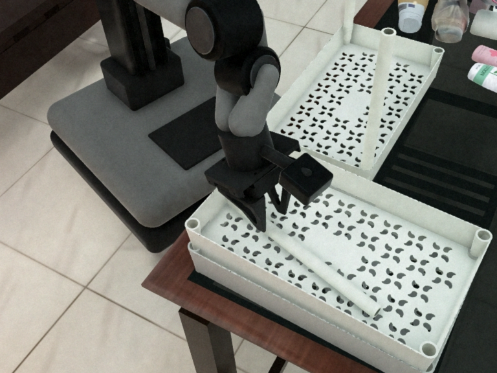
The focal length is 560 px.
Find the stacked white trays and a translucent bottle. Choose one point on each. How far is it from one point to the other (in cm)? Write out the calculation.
Stacked white trays: at (417, 219), depth ≈ 71.4 cm
Translucent bottle: at (455, 6), depth ≈ 106.5 cm
Offset in the image plane ≈ 42.7 cm
Depth offset = 106.5 − 71.4 = 35.1 cm
Straight-line distance = √(offset in the image plane² + depth offset²) = √(42.7² + 35.1²) = 55.3 cm
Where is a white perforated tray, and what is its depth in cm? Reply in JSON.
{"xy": [277, 120], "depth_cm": 90.5}
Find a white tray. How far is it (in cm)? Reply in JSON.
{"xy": [258, 293], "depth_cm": 68.4}
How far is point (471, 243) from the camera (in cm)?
68.6
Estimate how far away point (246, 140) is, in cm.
60.1
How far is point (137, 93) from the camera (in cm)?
131.1
